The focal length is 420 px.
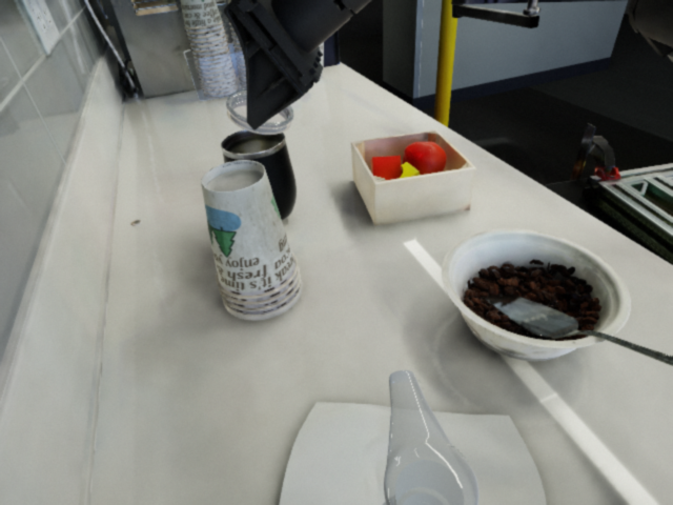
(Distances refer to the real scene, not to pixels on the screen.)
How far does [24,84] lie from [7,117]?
94mm

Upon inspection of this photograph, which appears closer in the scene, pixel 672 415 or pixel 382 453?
pixel 382 453

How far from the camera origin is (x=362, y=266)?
1.609ft

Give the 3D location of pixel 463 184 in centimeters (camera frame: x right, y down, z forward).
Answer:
(16.3, -8.7, 53.8)

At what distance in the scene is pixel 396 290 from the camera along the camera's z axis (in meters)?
0.455

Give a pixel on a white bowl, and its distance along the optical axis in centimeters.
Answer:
(521,251), 43.2 centimeters

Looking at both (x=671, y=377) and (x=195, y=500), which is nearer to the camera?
(x=195, y=500)

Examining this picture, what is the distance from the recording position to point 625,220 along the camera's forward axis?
0.656 m

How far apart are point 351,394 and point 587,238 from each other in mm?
350

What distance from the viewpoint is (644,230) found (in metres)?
0.634

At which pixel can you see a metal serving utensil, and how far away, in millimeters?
[543,317], 368 millimeters

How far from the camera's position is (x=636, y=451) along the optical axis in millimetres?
306

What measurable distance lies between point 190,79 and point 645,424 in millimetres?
1130

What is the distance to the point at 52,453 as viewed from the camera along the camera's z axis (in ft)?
0.950

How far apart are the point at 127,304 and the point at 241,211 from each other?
20.5 centimetres

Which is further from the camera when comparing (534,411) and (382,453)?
(534,411)

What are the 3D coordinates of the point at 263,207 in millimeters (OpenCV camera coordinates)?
(-66, -41, 378)

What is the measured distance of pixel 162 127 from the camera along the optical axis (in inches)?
35.22

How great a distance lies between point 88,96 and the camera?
0.744m
